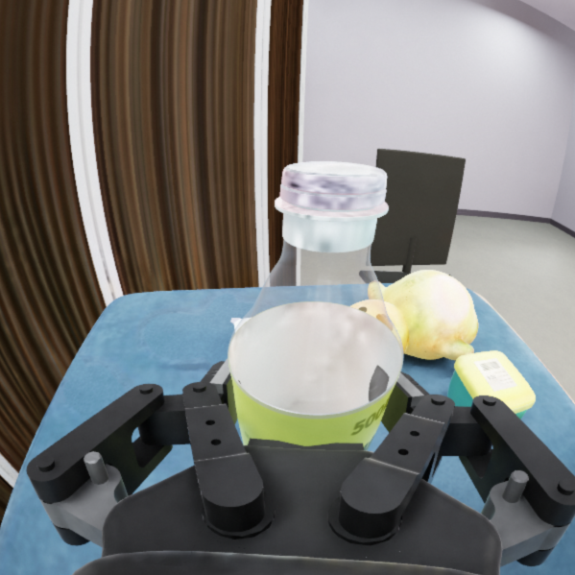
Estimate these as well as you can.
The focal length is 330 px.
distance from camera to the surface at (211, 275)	108.3 centimeters
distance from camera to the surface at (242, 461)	6.1 centimeters
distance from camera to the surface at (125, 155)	73.5 centimeters
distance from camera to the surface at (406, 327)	39.0 centimeters
